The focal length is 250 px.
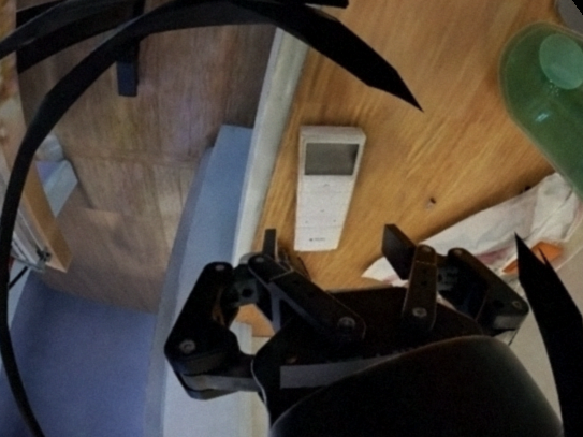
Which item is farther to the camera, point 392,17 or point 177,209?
point 177,209

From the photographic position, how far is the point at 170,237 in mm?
1438

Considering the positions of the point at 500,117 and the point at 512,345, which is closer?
the point at 500,117

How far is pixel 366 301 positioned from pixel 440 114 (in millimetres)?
150

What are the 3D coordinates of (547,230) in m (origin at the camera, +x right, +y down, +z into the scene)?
(0.412, 0.018, 0.256)

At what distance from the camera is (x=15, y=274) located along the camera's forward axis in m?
0.553

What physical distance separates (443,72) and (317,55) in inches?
3.45

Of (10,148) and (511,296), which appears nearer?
(511,296)

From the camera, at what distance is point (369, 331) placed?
0.075 metres

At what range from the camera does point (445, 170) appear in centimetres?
19.4

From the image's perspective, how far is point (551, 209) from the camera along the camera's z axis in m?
0.186

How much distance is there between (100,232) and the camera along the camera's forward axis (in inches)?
53.60

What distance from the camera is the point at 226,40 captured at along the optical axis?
2.165ft

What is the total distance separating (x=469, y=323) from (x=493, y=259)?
22.9 centimetres

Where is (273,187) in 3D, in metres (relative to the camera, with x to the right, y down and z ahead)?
(-0.015, -0.025, 0.202)

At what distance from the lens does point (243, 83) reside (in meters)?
0.788

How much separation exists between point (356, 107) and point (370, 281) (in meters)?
0.268
